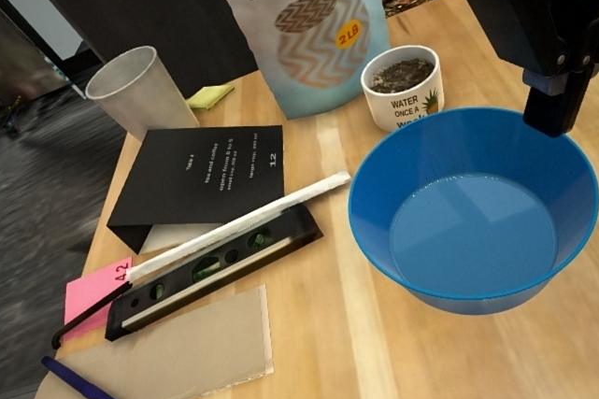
Input: how long is the black spirit level actually, not in the image
Measure in cm. No need to be exact. Answer in a sentence.
Output: It comes to about 23 centimeters.
Input: Out of the translucent cup near (134, 100) and the dark blue pen near (66, 375), which one is the farther away? Tell me briefly.
Output: Probably the translucent cup.
